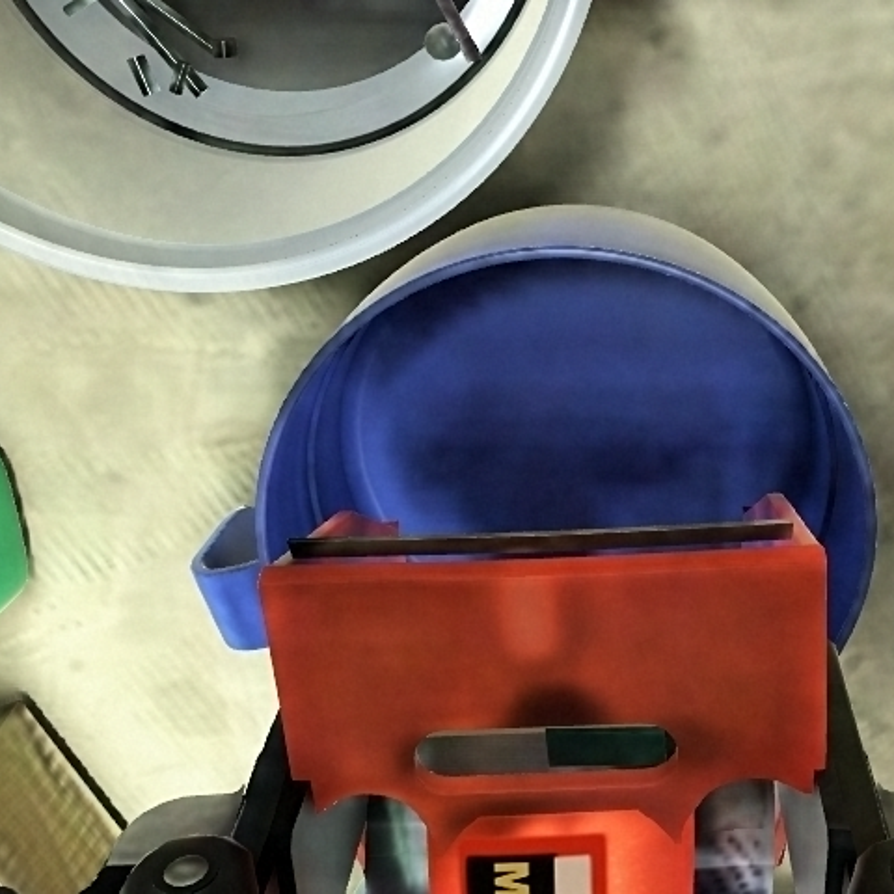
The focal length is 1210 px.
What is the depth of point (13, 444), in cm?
25.2
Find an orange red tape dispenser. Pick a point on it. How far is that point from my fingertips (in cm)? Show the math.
Where the fingertips would meet: at (575, 683), depth ≈ 15.8 cm
Orange red tape dispenser: at (526, 738), depth ≈ 15.4 cm
Ahead = object depth - fingertip depth = 15.4 - 15.8 = -0.4 cm
Right of the fingertips ≈ -0.6 cm
Down from the fingertips ≈ 0.6 cm
Distance = √(ahead² + right² + down²) = √((-0.4)² + (-0.6)² + 0.6²) = 0.9 cm
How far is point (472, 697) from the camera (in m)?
0.120
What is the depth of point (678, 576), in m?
0.115
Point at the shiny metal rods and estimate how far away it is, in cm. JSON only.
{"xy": [187, 75], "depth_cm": 21.3}
